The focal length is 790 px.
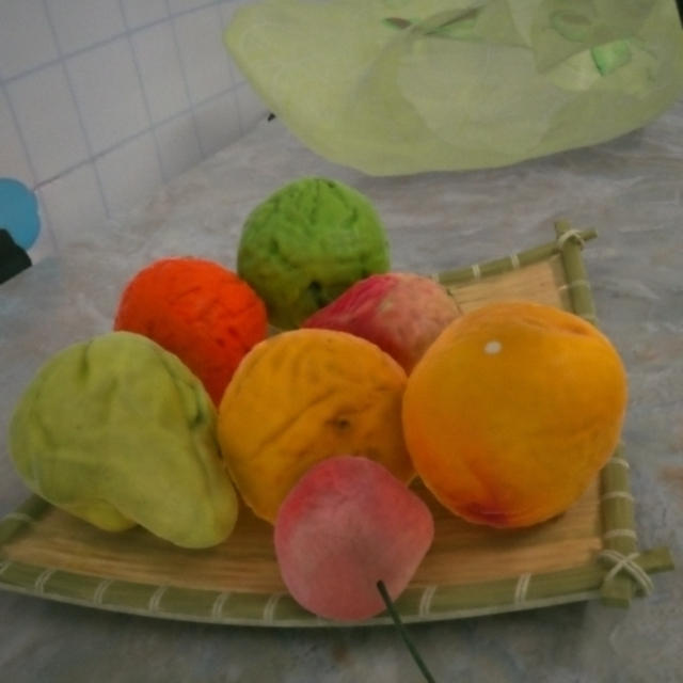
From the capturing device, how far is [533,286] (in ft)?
1.19

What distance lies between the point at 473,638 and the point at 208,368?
0.14 m

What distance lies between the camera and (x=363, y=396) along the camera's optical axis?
0.792 feet

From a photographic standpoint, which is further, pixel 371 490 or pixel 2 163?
pixel 2 163

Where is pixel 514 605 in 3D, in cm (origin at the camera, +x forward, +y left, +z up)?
(21.4, -4.7, -7.2)

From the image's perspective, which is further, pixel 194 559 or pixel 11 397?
pixel 11 397

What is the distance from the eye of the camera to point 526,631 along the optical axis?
0.23 meters

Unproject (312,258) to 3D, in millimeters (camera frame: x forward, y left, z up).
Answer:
(330, 12, 35)

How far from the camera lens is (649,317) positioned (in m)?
0.36

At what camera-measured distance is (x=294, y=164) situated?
2.113 ft

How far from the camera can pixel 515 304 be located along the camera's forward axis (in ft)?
0.77

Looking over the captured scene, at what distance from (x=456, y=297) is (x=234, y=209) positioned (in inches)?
9.75

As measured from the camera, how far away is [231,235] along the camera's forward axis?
52.9cm

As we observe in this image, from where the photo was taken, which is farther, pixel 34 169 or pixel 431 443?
pixel 34 169

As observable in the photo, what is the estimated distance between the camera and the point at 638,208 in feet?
1.53

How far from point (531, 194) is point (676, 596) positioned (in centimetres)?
32.9

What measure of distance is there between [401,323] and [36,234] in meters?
0.39
